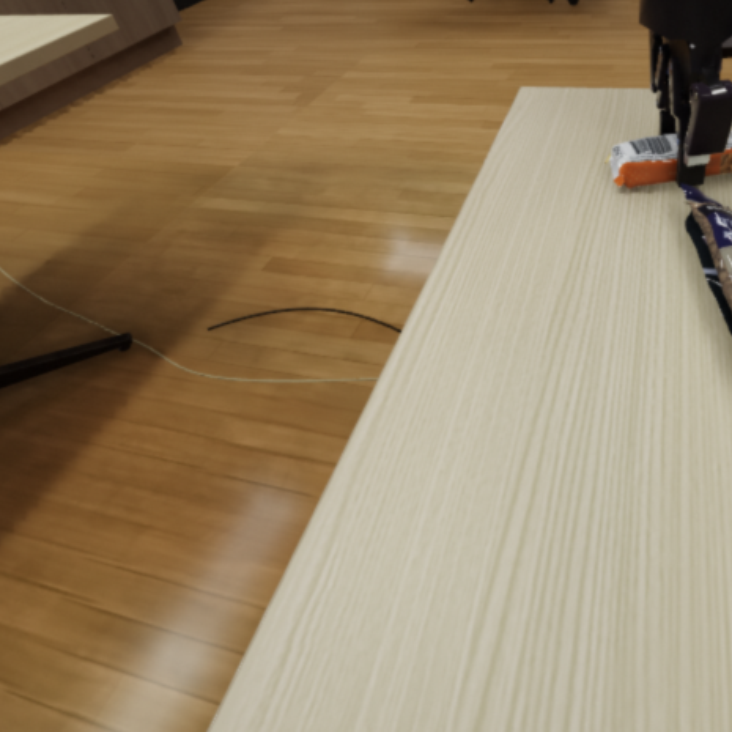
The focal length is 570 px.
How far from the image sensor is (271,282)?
161.3 cm

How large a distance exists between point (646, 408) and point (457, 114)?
1.952 m

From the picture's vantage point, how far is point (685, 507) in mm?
264

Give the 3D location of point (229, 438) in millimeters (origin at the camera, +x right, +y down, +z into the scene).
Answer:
(-232, 107, 1327)

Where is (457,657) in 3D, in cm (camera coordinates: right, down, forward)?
(4.4, 11.0, 26.8)

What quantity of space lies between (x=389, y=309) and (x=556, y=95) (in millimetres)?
916

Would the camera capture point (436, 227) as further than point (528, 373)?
Yes

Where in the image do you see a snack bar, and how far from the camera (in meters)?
(713, 238), 0.316 meters

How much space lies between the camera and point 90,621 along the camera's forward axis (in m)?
1.182

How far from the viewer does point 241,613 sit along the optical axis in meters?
1.101

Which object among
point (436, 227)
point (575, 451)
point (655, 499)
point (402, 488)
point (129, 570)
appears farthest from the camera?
point (436, 227)

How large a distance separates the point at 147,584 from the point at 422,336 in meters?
0.942

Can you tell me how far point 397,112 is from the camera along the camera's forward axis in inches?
82.63

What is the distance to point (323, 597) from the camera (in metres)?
0.302

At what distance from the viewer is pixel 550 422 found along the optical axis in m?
0.312

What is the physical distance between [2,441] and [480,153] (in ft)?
4.445

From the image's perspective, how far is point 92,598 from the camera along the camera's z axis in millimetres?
1205

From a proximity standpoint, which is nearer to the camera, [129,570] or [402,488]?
[402,488]
